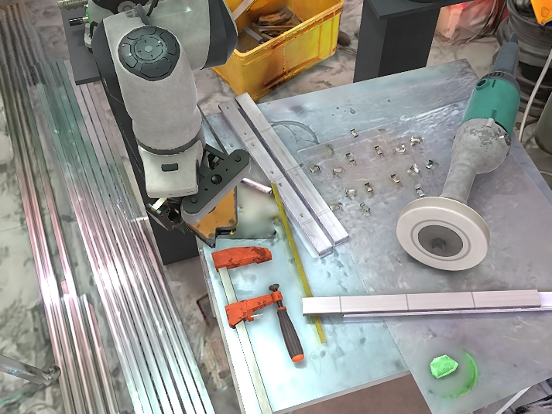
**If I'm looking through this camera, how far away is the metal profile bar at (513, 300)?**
3.1 feet

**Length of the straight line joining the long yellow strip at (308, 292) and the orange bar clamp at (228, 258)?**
0.4 feet

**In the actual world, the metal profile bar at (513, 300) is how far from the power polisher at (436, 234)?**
0.5 feet

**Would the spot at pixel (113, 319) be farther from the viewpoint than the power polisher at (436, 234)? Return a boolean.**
true

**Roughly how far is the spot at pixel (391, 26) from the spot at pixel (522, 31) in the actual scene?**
3.1 feet

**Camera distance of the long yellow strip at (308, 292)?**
3.2 feet

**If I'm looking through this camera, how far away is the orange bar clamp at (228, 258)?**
3.2 feet

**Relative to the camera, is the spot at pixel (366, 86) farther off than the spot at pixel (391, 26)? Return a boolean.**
false

